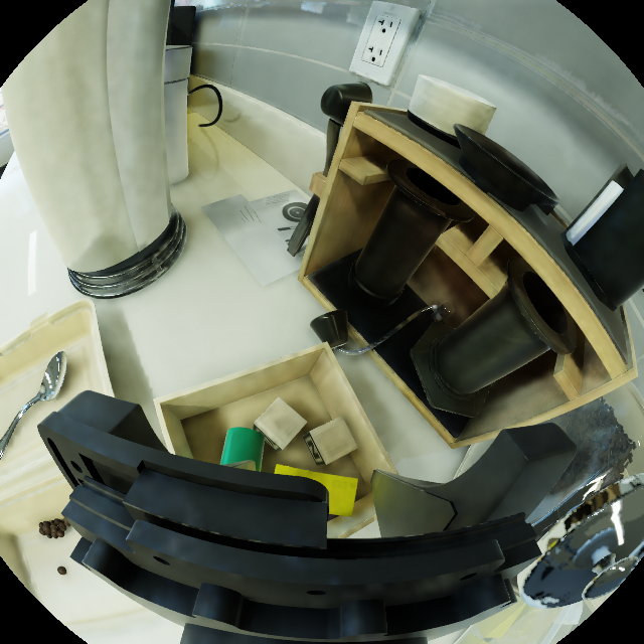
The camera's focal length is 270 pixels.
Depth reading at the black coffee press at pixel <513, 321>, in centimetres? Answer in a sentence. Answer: It's 15.8 cm away.
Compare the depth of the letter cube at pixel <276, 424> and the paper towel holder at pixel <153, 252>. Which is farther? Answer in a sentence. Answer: The paper towel holder is further.
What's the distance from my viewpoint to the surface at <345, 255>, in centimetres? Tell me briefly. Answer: 32.9 cm from the camera.
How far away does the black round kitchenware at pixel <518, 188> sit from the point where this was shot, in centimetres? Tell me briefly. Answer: 10.3 cm, roughly.
